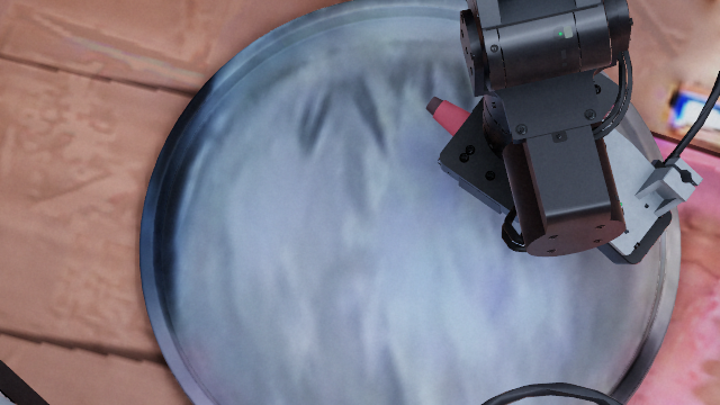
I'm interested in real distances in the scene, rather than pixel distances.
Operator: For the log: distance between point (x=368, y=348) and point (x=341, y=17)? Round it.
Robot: 0.2 m.
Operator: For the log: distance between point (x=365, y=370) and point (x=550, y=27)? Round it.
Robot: 0.3 m.
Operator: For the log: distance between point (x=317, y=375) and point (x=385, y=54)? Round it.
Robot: 0.2 m.
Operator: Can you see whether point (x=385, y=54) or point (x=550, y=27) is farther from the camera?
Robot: Point (x=385, y=54).
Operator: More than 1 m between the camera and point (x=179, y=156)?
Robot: Yep.
